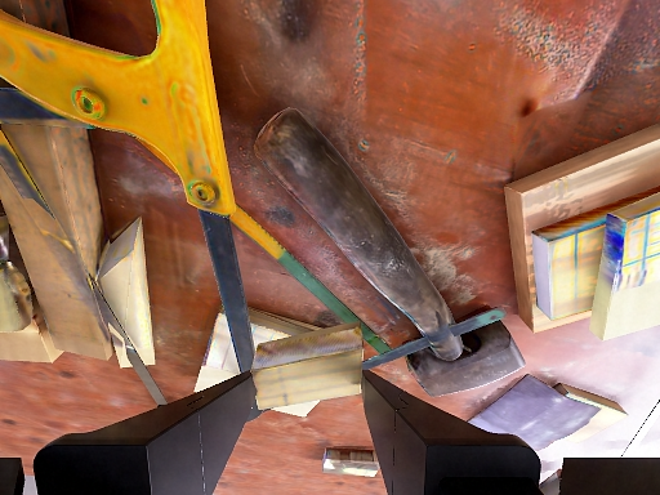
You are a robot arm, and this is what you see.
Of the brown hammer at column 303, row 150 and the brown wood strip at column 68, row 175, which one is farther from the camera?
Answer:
the brown wood strip
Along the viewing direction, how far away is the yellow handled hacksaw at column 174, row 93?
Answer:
10.7 cm
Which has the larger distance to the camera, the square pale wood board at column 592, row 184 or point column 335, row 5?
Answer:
the square pale wood board at column 592, row 184
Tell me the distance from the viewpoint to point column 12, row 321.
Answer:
18.9 cm
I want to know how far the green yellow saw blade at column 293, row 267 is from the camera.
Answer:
20.5 cm
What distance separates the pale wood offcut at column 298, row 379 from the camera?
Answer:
12.8 cm
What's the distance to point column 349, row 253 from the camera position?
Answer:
16.0 cm
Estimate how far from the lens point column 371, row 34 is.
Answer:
13.6 cm
